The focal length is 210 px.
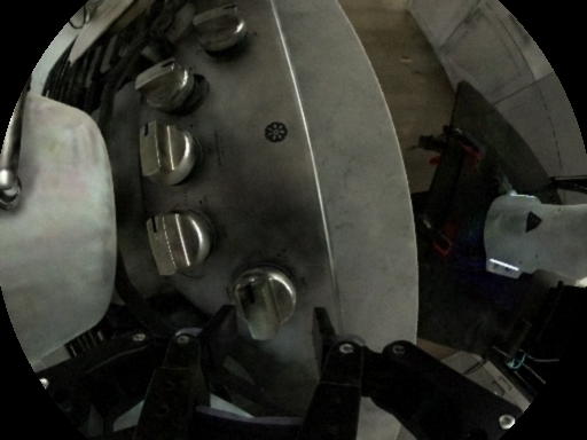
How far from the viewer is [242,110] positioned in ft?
0.45

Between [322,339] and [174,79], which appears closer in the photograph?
[322,339]

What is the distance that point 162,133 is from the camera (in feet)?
0.35

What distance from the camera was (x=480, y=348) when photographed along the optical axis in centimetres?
32.9

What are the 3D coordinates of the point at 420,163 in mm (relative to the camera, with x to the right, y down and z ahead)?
(731, -327, 1011)

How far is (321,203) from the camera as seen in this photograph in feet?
0.47

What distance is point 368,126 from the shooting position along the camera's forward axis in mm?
142

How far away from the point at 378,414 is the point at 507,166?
1.827 ft

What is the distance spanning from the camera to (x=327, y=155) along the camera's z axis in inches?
5.78

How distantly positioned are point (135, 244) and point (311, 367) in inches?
8.83

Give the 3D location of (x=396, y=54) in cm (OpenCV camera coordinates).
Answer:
(69.0, -111.4, 95.6)

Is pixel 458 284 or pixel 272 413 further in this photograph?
pixel 458 284

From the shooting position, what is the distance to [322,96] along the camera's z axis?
0.470 ft

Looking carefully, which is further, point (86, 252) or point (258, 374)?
point (258, 374)

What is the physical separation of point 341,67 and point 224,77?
98 millimetres

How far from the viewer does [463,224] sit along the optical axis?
0.31 meters

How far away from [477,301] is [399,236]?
17.24 inches
